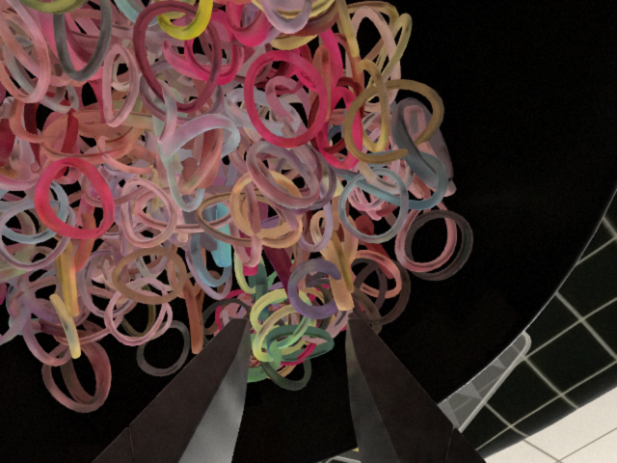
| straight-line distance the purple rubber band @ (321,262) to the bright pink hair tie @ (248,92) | 49 mm |
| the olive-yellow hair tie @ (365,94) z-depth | 76 mm |
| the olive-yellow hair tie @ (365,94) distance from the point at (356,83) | 12 mm |
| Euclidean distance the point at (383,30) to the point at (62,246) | 101 mm |
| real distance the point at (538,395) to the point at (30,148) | 264 mm |
